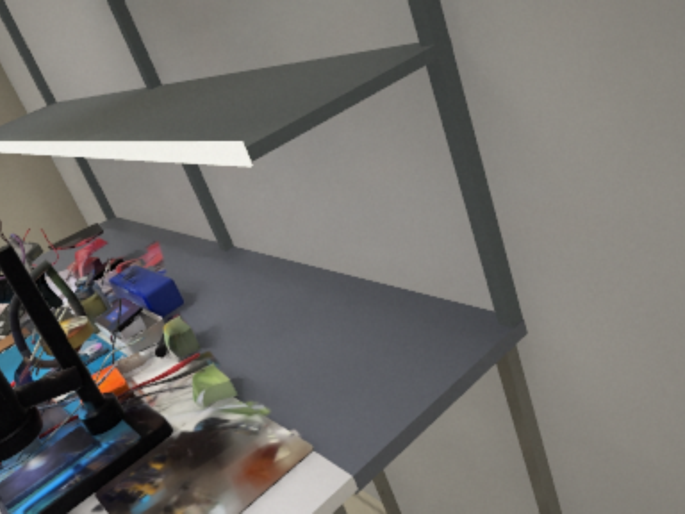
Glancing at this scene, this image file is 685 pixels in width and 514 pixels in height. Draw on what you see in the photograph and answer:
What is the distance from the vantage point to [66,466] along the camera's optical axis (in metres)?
1.09

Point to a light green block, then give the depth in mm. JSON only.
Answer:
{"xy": [204, 384], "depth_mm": 1163}

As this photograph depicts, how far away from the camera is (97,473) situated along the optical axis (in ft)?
3.46

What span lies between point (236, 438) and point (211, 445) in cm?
4.3

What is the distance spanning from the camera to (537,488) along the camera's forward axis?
49.01 inches

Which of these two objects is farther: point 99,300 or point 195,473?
point 99,300

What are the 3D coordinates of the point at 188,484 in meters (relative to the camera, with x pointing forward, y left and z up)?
(0.990, 0.230, -0.338)

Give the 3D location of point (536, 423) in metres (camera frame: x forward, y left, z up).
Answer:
(1.187, -0.340, -0.294)

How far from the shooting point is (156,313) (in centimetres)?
154.2

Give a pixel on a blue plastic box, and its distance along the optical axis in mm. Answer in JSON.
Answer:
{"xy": [156, 291], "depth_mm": 1535}

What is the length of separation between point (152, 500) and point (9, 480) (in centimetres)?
28.7

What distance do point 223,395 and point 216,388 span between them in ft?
0.06

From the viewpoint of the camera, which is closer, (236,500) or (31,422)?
(236,500)

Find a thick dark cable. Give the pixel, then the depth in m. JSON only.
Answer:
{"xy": [50, 272], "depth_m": 1.271}

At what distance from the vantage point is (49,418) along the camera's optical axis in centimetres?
121.2

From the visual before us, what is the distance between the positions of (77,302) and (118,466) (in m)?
0.36

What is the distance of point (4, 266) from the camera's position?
1.03 metres

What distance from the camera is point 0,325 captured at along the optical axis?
71.60 inches

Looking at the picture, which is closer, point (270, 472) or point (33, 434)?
point (270, 472)

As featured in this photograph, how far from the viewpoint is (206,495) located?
37.65 inches
